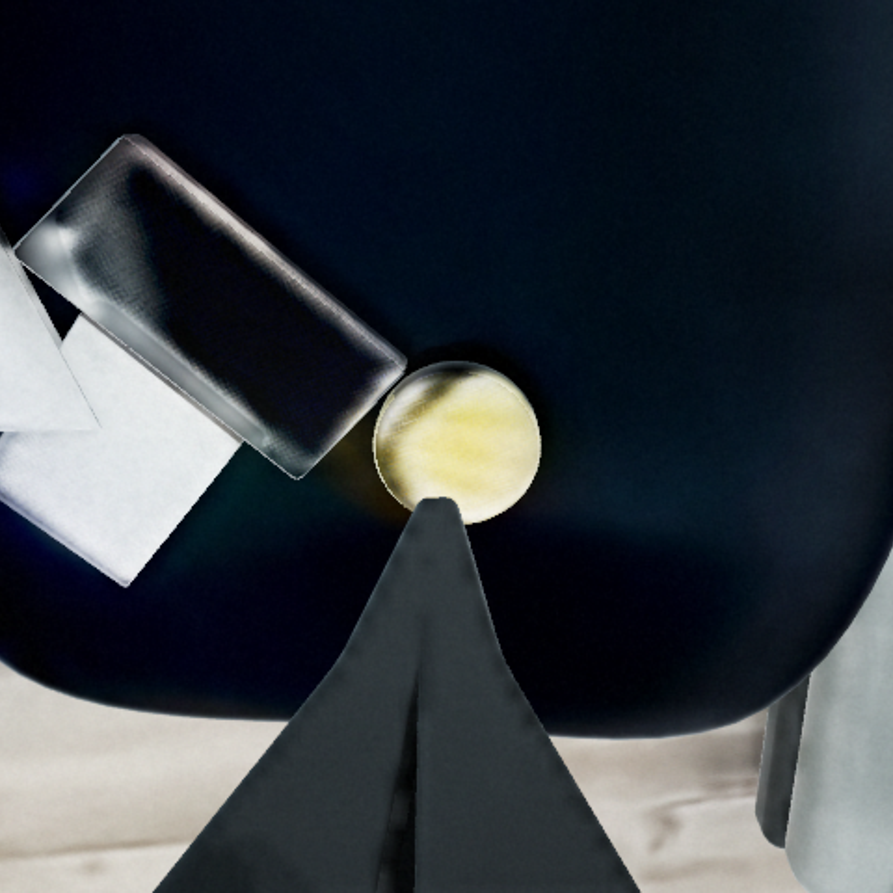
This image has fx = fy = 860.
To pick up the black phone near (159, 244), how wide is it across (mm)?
~80 mm

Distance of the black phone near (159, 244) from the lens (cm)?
~37.8 cm

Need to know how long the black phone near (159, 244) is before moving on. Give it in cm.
~15.9 cm

